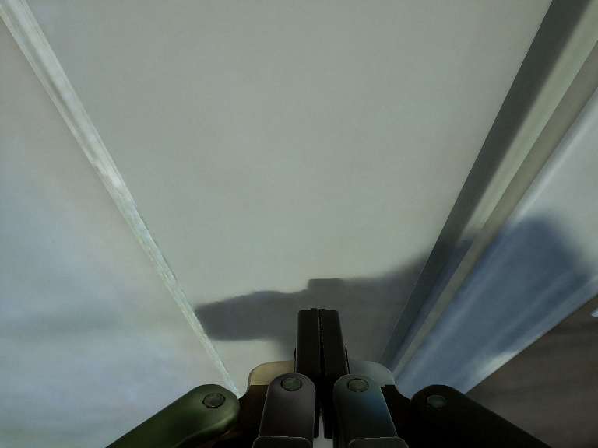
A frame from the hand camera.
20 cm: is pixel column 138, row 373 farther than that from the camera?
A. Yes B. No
A.
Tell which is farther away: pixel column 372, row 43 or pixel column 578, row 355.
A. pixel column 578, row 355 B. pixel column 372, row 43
A.
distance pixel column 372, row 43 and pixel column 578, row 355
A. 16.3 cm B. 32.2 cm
B.
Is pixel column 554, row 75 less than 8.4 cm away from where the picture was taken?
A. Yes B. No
B.
